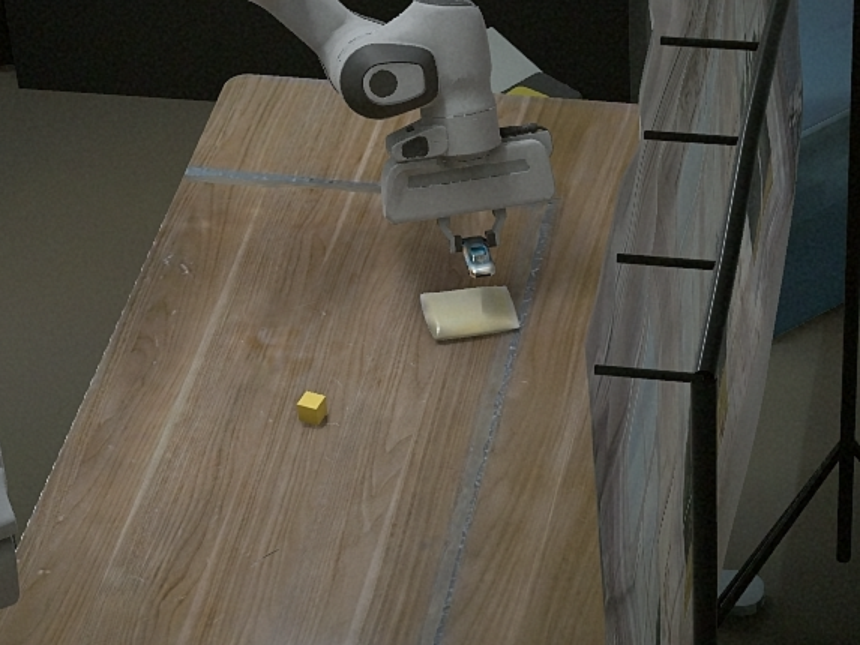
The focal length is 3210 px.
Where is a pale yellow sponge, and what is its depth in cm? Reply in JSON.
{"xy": [464, 306], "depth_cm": 373.2}
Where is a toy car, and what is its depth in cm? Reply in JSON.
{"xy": [481, 251], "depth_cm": 370.6}
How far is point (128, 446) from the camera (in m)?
3.619
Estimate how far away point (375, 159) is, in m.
3.999
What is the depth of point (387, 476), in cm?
354.2
